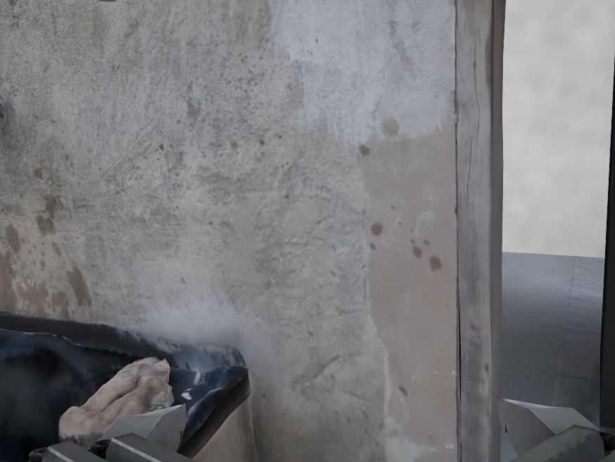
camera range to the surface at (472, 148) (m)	0.595
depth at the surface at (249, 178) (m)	0.708
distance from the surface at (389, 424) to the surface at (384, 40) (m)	0.414
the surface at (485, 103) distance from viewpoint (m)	0.580
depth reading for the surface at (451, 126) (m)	0.597
